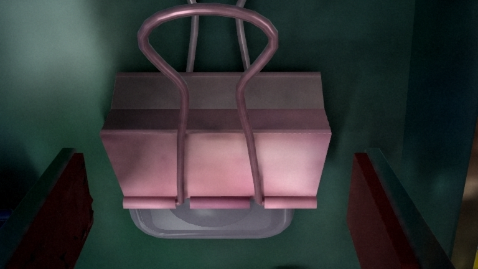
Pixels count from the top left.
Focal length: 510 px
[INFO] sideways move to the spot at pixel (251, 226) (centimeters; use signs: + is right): 0.8
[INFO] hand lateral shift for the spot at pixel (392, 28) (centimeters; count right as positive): 4.2
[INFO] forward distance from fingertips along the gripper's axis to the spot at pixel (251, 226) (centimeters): 0.9
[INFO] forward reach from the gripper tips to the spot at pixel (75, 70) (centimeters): 1.4
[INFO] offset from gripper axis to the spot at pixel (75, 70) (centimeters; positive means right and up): (-3.8, 2.7)
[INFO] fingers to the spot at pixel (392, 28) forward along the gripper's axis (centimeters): 1.2
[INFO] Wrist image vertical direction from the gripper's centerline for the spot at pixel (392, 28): up
